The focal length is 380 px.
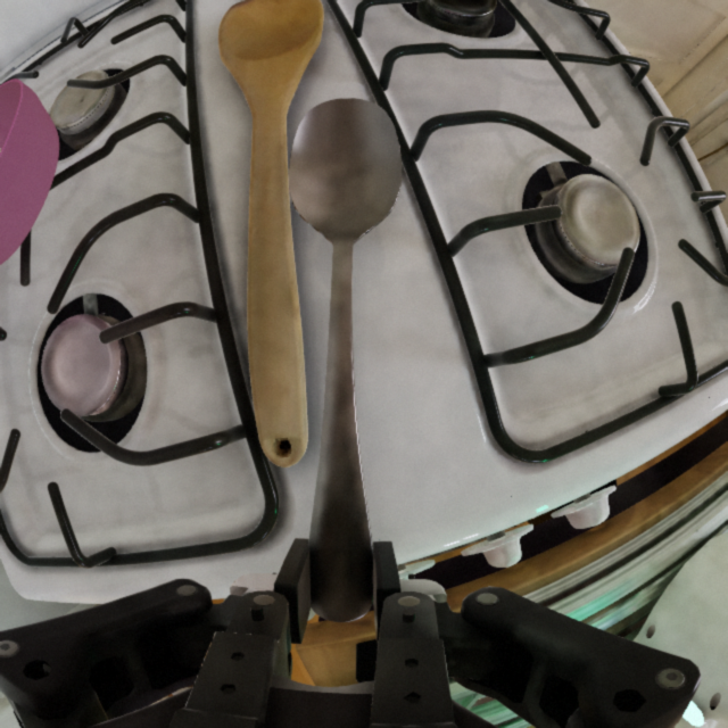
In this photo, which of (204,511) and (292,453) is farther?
(204,511)

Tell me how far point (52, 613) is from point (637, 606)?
1.744 feet

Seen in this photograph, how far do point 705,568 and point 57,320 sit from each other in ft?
1.77

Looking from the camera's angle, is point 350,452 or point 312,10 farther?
point 312,10

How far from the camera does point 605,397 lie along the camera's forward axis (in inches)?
7.40

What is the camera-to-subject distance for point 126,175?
0.20m

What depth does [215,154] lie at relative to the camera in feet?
0.58

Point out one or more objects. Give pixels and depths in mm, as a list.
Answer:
- wooden spoon (266, 65): 164 mm
- stove grate (670, 391): 164 mm

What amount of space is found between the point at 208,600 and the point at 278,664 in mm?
26

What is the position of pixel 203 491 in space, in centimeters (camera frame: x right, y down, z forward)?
(-9.0, 7.2, 19.0)

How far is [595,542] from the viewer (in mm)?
224

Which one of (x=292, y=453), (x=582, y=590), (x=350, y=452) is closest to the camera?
(x=350, y=452)

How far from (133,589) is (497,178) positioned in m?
0.33

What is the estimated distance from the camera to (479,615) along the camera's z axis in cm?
6.8

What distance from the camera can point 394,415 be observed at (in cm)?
16.9

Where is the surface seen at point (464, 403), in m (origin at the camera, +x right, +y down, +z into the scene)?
(0.046, 0.018, 0.169)

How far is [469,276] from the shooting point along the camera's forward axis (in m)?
0.20

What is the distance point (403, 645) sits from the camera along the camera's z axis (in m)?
0.06
